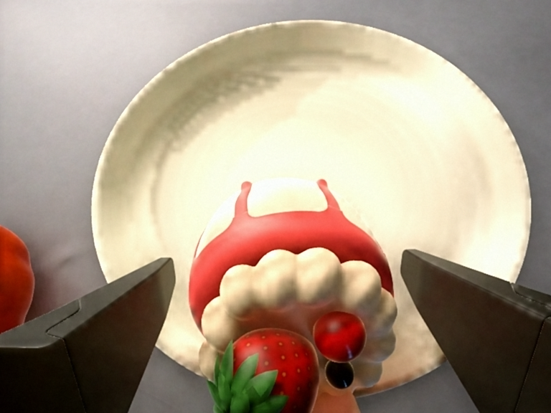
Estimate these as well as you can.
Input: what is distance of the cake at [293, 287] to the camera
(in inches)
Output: 3 inches from the camera.
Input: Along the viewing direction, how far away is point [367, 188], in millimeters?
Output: About 159 millimeters.
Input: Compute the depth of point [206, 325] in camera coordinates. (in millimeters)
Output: Approximately 77 millimeters.
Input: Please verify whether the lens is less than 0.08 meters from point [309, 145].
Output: No
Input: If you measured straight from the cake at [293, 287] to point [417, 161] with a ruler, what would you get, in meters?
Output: It comes to 0.13 meters.
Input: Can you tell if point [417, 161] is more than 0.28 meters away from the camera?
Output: No
